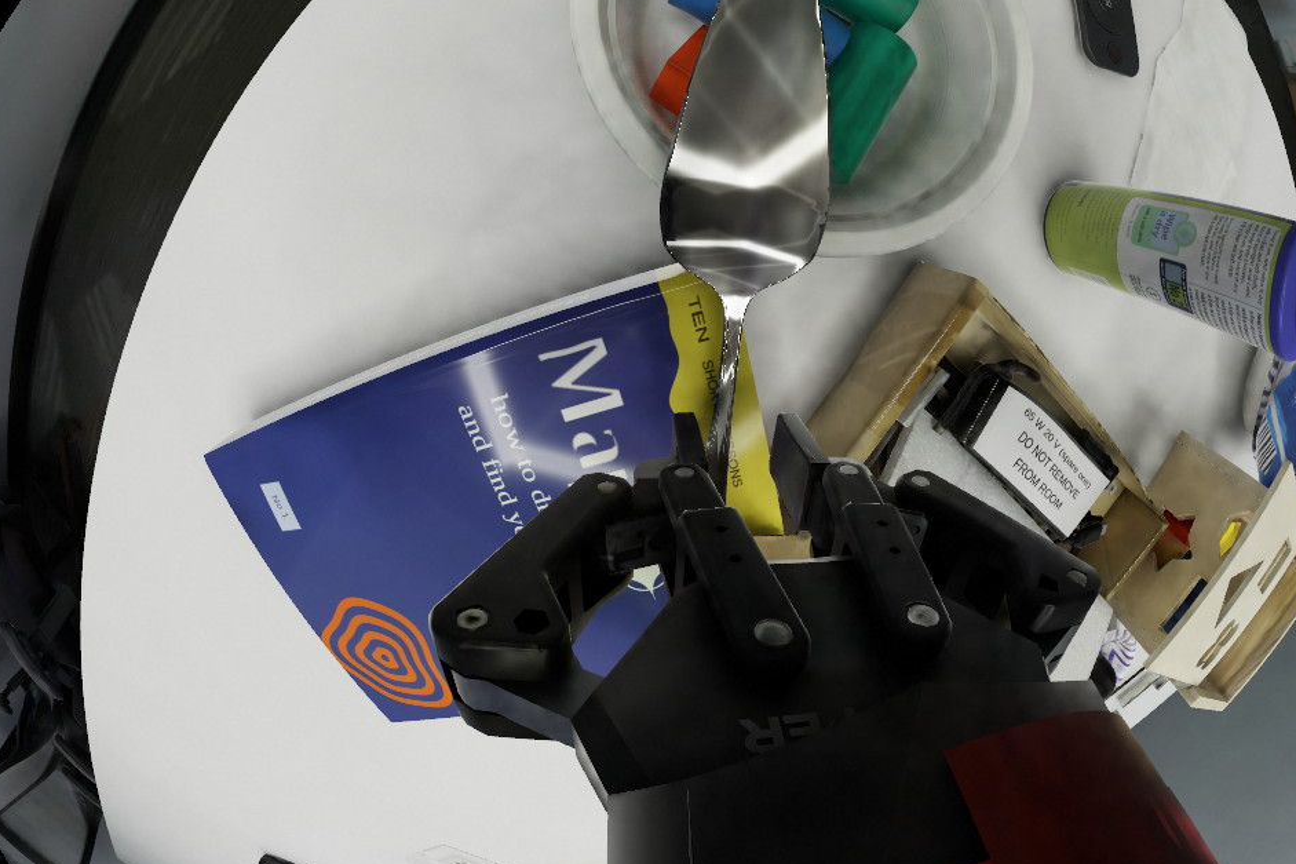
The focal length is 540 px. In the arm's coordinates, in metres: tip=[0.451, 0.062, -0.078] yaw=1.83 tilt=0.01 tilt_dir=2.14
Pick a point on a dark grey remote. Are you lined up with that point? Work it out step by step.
Dark grey remote: at (1112, 35)
Spot straight below the gripper: (728, 428)
Error right in the image ≈ 0.207 m
Error up in the image ≈ 0.205 m
Image right, in the arm's axes = (cos(yaw), sin(yaw)) = (cos(1.83), sin(1.83)) = (-0.256, 0.967)
Image up, in the arm's axes = (-sin(yaw), cos(yaw)) = (-0.967, -0.256)
Move = error right * image right + error up * image up = 0.207 * (-0.256, 0.967) + 0.205 * (-0.967, -0.256) = (-0.251, 0.148) m
Goal = tip + move = (0.451, 0.062) + (-0.251, 0.148) = (0.200, 0.210) m
Distance to move = sqrt((-0.251)^2 + 0.148^2) = 0.291 m
Lined up (within 0.02 m)? 0.291 >= 0.02, so no
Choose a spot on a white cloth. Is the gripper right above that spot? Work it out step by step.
White cloth: at (1201, 141)
Spot straight below the gripper: (728, 428)
Error right in the image ≈ 0.315 m
Error up in the image ≈ 0.176 m
Image right, in the arm's axes = (cos(yaw), sin(yaw)) = (cos(1.83), sin(1.83)) = (-0.256, 0.967)
Image up, in the arm's axes = (-sin(yaw), cos(yaw)) = (-0.967, -0.256)
Move = error right * image right + error up * image up = 0.315 * (-0.256, 0.967) + 0.176 * (-0.967, -0.256) = (-0.251, 0.260) m
Goal = tip + move = (0.451, 0.062) + (-0.251, 0.260) = (0.200, 0.322) m
Distance to move = sqrt((-0.251)^2 + 0.260^2) = 0.361 m
Lined up (within 0.02 m)? 0.361 >= 0.02, so no
